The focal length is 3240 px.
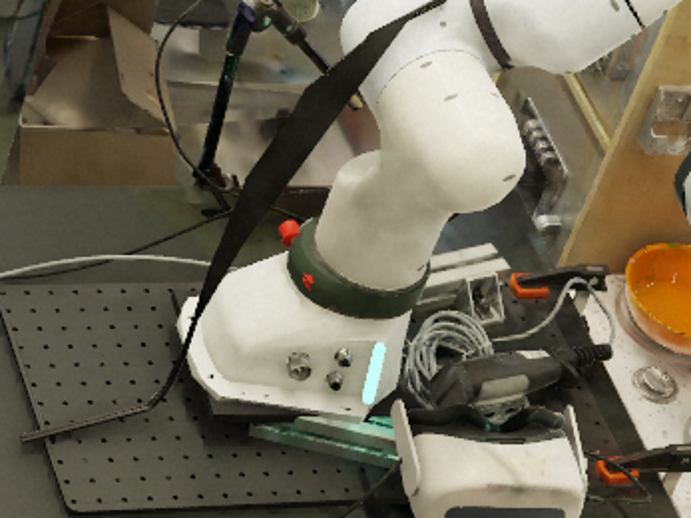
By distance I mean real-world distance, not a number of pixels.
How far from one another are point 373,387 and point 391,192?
245 mm

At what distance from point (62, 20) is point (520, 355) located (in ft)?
2.794

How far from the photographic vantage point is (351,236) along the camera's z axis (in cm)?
302.0

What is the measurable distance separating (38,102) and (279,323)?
34.89 inches

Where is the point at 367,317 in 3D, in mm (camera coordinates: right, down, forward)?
(21, 55, 3065)

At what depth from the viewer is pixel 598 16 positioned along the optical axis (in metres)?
2.904

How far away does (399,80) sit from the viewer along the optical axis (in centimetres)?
292.3

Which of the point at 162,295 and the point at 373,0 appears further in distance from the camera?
the point at 162,295

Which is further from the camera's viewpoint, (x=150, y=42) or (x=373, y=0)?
(x=150, y=42)

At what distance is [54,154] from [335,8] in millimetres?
632

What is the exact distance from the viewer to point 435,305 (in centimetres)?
333.1

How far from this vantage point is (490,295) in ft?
10.995

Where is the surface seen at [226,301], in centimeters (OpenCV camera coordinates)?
(-11.4, 4.1, 310.1)

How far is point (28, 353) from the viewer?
3118 mm

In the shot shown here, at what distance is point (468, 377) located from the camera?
3174 millimetres

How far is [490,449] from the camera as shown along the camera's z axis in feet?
9.796
